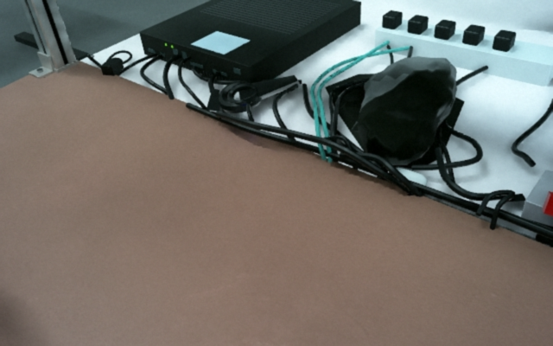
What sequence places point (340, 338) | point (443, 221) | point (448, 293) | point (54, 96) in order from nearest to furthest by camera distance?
point (340, 338) → point (448, 293) → point (443, 221) → point (54, 96)

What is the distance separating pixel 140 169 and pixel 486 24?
2.163ft

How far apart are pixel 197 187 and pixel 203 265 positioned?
0.12 m

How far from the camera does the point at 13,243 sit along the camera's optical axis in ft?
1.79

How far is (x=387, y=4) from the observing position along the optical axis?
1024 millimetres

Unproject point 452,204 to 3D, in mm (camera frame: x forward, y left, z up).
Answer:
(550, -187, -34)

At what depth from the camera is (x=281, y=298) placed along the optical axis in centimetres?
46.0

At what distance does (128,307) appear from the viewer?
0.47m

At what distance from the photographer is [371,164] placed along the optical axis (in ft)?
1.87

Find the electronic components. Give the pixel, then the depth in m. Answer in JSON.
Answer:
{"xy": [508, 197], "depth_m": 0.501}

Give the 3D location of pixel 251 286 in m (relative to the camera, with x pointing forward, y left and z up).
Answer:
(0.474, 0.023, -0.104)

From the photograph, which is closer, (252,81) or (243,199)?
(243,199)

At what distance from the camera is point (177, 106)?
0.75 m

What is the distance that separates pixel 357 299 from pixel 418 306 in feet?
0.17

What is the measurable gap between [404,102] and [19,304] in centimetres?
47.3

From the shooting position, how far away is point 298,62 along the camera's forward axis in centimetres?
83.7

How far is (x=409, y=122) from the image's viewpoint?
0.60m

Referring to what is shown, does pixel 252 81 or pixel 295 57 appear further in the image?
pixel 295 57
